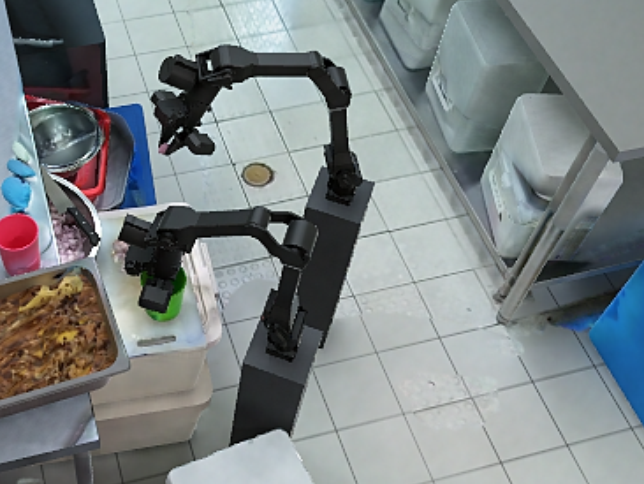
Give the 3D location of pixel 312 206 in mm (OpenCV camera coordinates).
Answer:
(-28, -86, 2215)

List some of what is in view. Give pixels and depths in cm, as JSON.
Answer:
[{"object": "steel food pan", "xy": [81, 266], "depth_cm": 166.5}]

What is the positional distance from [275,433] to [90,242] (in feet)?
2.00

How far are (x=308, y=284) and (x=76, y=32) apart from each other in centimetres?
91.7

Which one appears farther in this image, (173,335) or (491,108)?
(491,108)

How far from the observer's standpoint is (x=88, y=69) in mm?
2331

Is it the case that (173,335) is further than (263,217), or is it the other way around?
(173,335)

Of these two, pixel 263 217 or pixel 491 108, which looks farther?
pixel 491 108

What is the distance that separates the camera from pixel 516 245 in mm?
2777

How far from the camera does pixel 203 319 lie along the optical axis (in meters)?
1.99

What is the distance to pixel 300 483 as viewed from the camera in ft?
6.61

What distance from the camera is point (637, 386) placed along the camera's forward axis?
106.68 inches

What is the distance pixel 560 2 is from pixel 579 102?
35.7 centimetres

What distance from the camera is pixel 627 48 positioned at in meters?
2.40

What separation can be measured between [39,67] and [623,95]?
145.6 cm

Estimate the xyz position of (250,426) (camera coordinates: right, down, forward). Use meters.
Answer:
(-0.175, 0.445, 2.177)

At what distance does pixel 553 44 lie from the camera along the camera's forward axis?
237.3 cm

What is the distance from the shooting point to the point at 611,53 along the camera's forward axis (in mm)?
2381
